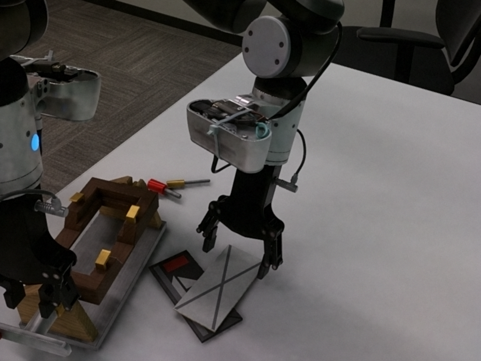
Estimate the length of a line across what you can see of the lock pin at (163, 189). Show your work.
True span ≈ 5.6 cm
Edges: (147, 182), (181, 197)
Span in the image = √((181 − 147)² + (197 − 182)²) = 37 px
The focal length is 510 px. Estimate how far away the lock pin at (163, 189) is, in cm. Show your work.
Distance from the camera = focal length × true span / span in the image = 510 × 5.6 / 37 = 77.2 cm
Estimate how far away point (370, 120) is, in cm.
93.5
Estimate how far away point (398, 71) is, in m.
1.518
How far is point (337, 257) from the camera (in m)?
0.667
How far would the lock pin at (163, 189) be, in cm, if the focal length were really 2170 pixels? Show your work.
Distance from the camera = focal length × true span / span in the image = 2170 × 5.6 / 37 = 328.4 cm
